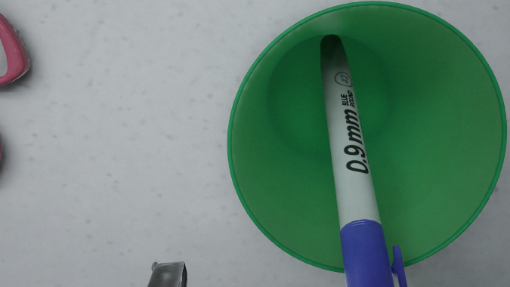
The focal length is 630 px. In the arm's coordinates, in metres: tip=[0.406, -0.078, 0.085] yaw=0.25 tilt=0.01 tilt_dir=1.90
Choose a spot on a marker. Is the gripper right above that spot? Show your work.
Marker: at (343, 122)
Going straight down, the gripper lands at: (347, 268)
Offset right in the image ≈ 0.003 m
Offset up in the image ≈ 0.031 m
Image right, in the arm's axes = (cos(yaw), sin(yaw)) = (cos(0.25), sin(0.25)) = (0.969, 0.247)
Image up, in the arm's axes = (-sin(yaw), cos(yaw)) = (-0.247, 0.969)
Move = offset right * image right + offset up * image up = 0.003 * (0.969, 0.247) + 0.031 * (-0.247, 0.969) = (-0.005, 0.031) m
Target = tip + move = (0.406, -0.078) + (-0.005, 0.031) = (0.401, -0.047) m
Distance to move = sqrt((-0.005)^2 + 0.031^2) = 0.031 m
Lined up (within 0.02 m)? 0.031 >= 0.02, so no
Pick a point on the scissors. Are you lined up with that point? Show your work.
Scissors: at (14, 65)
Going straight down, the gripper lands at: (347, 268)
Offset right in the image ≈ -0.114 m
Offset up in the image ≈ 0.042 m
Image right, in the arm's axes = (cos(yaw), sin(yaw)) = (cos(0.25), sin(0.25)) = (0.969, 0.247)
Image up, in the arm's axes = (-sin(yaw), cos(yaw)) = (-0.247, 0.969)
Move = offset right * image right + offset up * image up = -0.114 * (0.969, 0.247) + 0.042 * (-0.247, 0.969) = (-0.121, 0.013) m
Target = tip + move = (0.406, -0.078) + (-0.121, 0.013) = (0.285, -0.065) m
Distance to move = sqrt((-0.121)^2 + 0.013^2) = 0.122 m
Lined up (within 0.02 m)? 0.122 >= 0.02, so no
